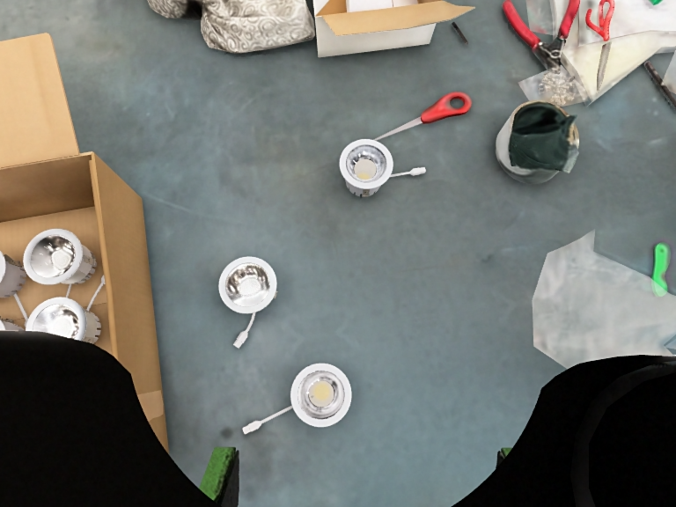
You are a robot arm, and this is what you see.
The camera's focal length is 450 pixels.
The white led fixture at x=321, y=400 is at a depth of 19.5 inches.
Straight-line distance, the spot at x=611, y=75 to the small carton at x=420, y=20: 11.5 inches.
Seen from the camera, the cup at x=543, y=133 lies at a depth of 21.7 inches.
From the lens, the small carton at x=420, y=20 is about 22.1 inches away.
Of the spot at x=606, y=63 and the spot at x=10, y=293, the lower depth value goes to the spot at x=10, y=293.
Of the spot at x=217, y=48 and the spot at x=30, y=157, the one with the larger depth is the spot at x=217, y=48.
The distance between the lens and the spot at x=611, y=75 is 24.8 inches.
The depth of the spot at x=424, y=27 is 24.2 inches.
